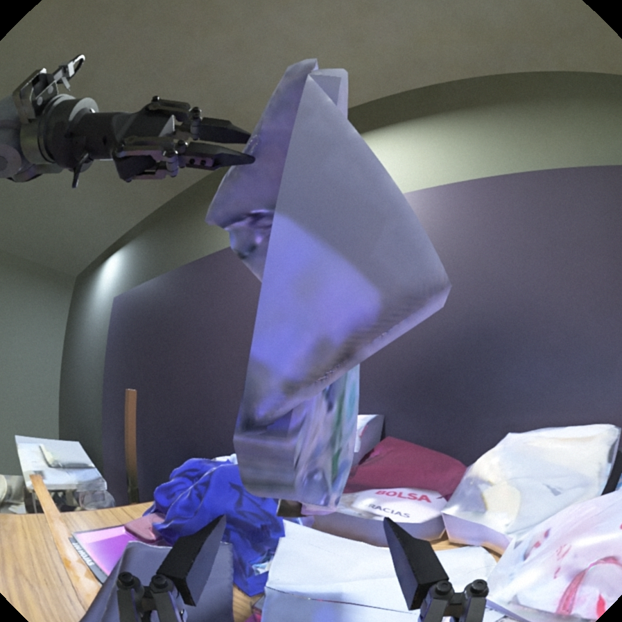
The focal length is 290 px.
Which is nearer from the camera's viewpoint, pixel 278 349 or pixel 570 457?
pixel 278 349

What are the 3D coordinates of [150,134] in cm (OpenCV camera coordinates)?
(-13.9, -15.4, 19.0)

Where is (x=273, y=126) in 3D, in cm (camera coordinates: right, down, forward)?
(-3.0, -14.9, 19.8)

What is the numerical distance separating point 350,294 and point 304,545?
0.424 meters

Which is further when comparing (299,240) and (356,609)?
(356,609)

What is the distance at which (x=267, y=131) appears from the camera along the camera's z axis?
0.202 meters

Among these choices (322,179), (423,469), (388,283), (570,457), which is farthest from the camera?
(423,469)

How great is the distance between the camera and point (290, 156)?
0.118 meters

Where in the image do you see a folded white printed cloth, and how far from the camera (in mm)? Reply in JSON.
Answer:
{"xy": [297, 202], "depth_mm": 107}

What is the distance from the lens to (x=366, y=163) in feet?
0.334

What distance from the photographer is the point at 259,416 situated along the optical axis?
85mm

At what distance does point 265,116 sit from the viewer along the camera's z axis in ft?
0.624

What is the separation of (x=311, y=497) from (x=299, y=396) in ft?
0.345

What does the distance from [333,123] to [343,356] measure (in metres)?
0.107

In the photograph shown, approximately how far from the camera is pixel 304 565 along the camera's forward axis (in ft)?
0.935

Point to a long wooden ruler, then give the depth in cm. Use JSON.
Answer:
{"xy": [41, 487], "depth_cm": 35.8}

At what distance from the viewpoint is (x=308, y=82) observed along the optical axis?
136mm

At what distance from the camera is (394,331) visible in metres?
0.089

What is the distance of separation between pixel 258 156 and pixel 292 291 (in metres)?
0.197
